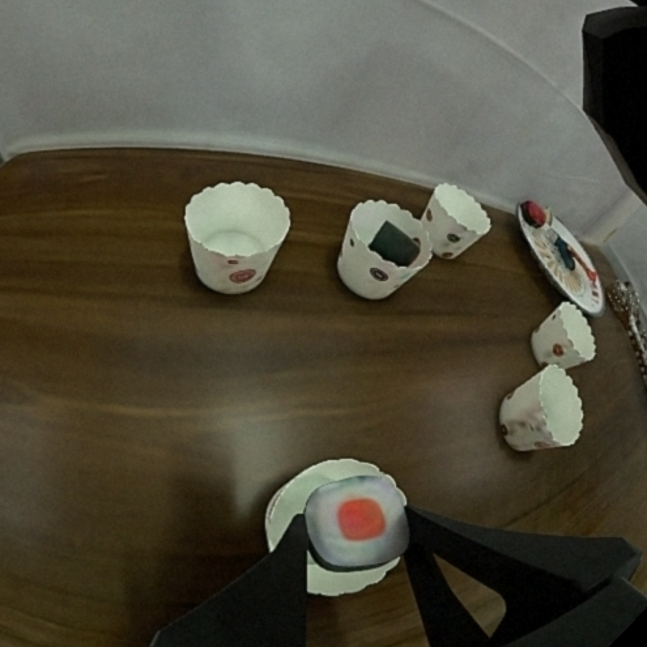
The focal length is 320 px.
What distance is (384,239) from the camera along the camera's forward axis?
0.19 meters

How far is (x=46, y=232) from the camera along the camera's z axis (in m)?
0.17

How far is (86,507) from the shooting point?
114 mm

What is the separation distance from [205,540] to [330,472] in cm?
7.2

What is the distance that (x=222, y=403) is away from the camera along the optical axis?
0.543 ft

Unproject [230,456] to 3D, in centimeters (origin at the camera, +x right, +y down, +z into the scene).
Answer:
(-4.6, 7.0, 15.3)

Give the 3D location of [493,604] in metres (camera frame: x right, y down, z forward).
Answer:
(0.124, 0.196, 0.146)

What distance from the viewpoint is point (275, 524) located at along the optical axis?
13.9cm

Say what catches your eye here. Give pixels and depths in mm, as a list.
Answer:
- sushi roll (354, 509): 96 mm
- white paper cup (448, 235): 256 mm

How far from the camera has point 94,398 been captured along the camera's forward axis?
0.463 feet

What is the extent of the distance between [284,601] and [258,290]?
7.22 inches

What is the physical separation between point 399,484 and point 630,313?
19.19 inches

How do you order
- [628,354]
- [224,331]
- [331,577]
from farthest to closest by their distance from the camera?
1. [628,354]
2. [224,331]
3. [331,577]

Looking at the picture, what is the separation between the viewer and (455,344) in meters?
0.24

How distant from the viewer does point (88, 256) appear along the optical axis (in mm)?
175

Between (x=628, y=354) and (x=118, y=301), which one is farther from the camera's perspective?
(x=628, y=354)

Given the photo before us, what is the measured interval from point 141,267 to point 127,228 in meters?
0.04

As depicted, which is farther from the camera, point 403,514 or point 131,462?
point 131,462
